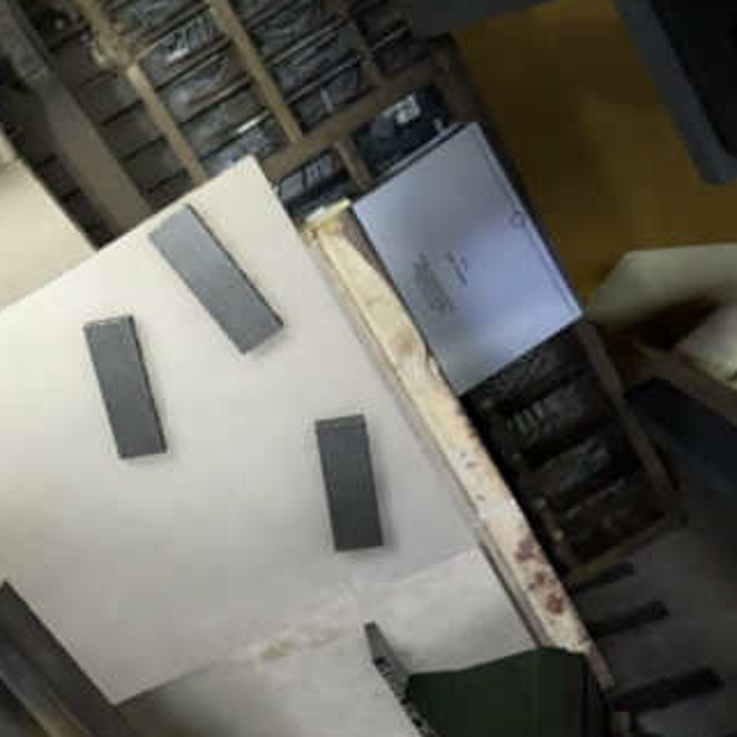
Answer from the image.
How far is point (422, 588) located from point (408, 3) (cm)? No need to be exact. ~44cm
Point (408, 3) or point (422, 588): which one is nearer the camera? Point (422, 588)
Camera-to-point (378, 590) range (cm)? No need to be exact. ~37cm
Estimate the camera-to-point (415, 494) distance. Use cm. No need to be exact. ~35cm
